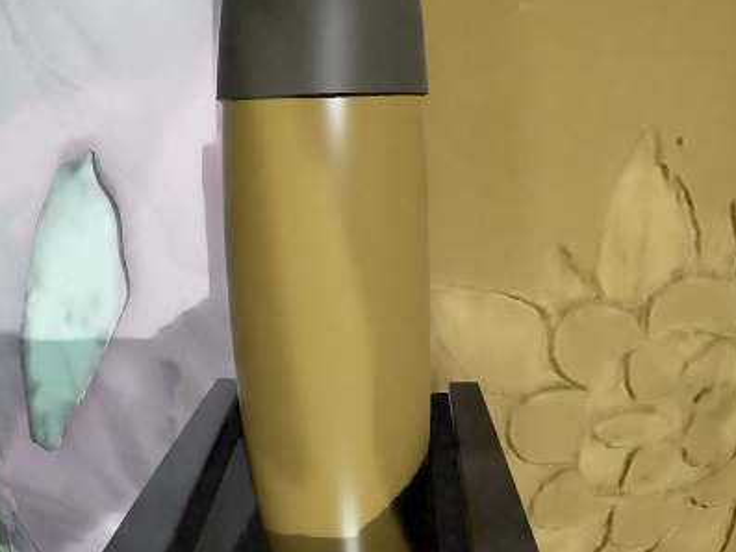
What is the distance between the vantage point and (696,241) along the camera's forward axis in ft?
0.477

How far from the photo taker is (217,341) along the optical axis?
0.613 ft

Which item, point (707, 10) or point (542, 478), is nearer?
point (707, 10)

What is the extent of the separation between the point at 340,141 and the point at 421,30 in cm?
1.4

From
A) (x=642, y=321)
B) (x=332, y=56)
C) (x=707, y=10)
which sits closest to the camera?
(x=332, y=56)

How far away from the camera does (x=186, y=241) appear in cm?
17.5

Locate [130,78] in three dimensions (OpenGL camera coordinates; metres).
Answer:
(-0.073, 0.059, -0.158)

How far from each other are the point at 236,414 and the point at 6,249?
16.3 cm

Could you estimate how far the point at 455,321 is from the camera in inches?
6.24

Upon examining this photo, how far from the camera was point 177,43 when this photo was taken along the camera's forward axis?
154 millimetres

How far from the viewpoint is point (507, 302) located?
15.6cm

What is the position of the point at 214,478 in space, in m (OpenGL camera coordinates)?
(-0.016, -0.021, -0.056)

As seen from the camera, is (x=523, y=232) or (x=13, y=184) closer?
(x=523, y=232)

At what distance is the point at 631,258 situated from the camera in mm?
149

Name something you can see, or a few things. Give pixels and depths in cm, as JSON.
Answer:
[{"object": "chisel", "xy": [312, 225], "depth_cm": 4.8}]

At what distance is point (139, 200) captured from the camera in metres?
0.171

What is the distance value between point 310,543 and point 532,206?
10.9 centimetres

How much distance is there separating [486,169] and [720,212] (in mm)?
70
